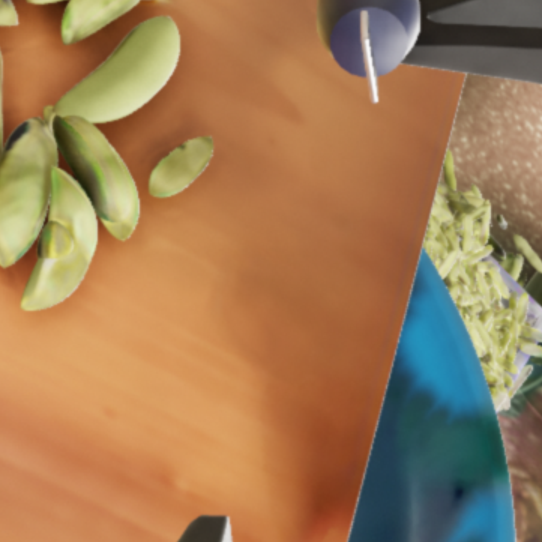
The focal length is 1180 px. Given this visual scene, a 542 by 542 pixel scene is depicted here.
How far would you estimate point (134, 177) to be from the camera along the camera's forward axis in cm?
30.4

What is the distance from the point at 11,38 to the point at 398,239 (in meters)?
0.120

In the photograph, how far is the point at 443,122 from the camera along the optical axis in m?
0.369

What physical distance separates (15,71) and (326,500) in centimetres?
13.2

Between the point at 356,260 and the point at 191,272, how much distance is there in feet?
0.171

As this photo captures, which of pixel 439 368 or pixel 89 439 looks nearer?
pixel 89 439

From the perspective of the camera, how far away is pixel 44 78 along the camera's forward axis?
303 millimetres

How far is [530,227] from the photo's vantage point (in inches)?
59.57

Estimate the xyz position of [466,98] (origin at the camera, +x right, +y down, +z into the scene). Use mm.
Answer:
(260, -230, 1552)

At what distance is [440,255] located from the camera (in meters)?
1.045

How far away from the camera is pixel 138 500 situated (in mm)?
270

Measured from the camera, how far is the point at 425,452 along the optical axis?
1.800ft

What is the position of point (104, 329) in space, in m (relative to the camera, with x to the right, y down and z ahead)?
(-0.039, 0.014, 0.283)

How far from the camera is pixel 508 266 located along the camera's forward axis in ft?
4.371

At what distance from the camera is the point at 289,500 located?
0.946ft

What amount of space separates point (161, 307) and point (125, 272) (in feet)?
0.040

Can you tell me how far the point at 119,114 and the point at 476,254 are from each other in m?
0.837

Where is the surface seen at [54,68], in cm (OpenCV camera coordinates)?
(-5.5, -5.2, 30.6)

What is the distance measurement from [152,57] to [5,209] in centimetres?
6.3
